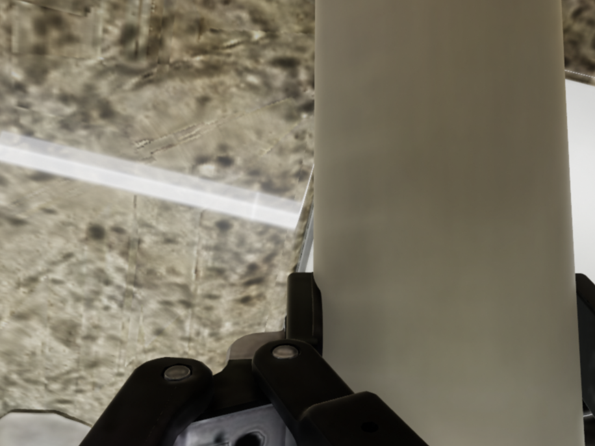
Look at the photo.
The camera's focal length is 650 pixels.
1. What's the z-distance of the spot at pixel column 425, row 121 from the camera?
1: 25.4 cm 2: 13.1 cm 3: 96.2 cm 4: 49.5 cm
2: 13.1 cm
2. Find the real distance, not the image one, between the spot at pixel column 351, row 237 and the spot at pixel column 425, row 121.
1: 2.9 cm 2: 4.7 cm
1: 2.9 cm
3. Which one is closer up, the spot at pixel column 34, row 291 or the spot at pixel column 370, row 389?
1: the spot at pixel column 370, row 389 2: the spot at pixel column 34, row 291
1: the spot at pixel column 370, row 389
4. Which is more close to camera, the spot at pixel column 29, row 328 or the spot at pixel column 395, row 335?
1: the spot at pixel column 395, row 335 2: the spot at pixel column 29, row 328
1: the spot at pixel column 395, row 335
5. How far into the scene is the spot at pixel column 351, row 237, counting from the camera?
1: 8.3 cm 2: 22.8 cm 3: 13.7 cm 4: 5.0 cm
3: 13.7 cm
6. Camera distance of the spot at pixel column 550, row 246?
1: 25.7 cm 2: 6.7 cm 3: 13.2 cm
3: 13.2 cm
